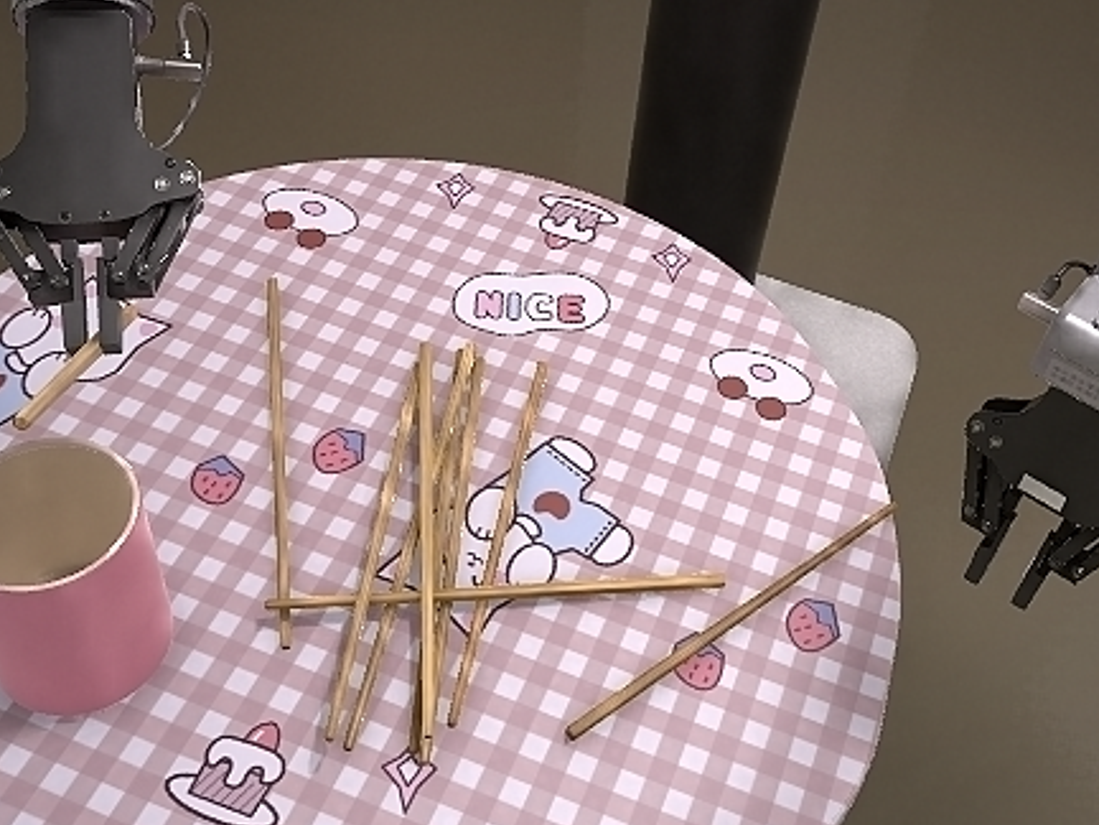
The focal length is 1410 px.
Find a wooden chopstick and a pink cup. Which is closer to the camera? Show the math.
Wooden chopstick: at (36, 406), depth ~ 44.1 cm
Pink cup: at (77, 627), depth ~ 63.0 cm
Comparison: 44.1 < 63.0
Answer: wooden chopstick
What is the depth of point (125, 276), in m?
0.57
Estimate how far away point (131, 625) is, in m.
0.66
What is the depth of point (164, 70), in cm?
60.7
